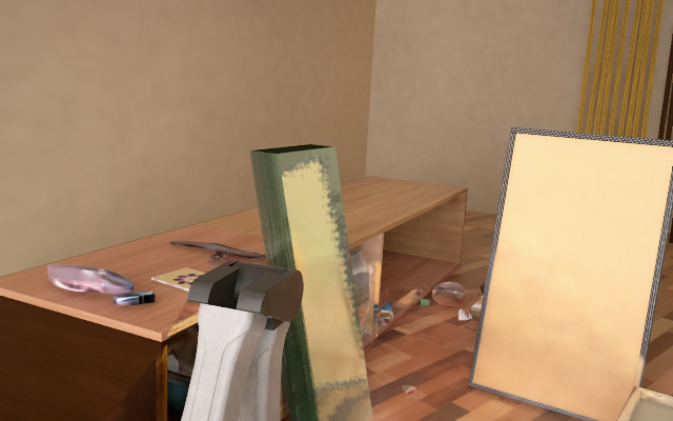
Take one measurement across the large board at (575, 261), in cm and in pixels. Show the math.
True size ≈ 65.8 cm
Edge pixels: (550, 412), (597, 134)
Apparent size = √((597 − 550)² + (412 − 134)²) = 282 px
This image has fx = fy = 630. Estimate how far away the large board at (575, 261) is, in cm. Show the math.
Distance from the camera = focal length × true size ÷ apparent size = 630 × 65.8 ÷ 282 = 147.0 cm
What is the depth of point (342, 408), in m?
1.312
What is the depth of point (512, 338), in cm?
153.7
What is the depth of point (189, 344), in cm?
144.5
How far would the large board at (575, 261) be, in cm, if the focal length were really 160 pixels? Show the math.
Distance from the camera = focal length × true size ÷ apparent size = 160 × 65.8 ÷ 282 = 37.3 cm
